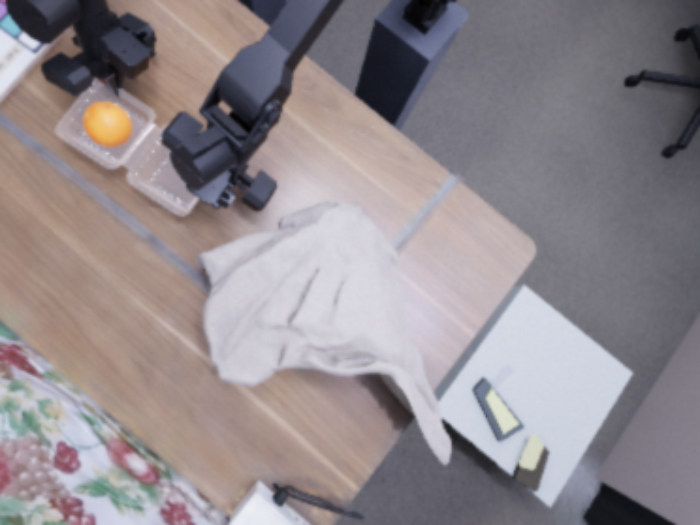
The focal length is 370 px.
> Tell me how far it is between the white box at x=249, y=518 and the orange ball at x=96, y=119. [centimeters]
69
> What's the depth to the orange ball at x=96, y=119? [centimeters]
58
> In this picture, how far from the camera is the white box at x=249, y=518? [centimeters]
58
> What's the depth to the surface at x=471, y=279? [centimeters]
73
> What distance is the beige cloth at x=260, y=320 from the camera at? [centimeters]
51
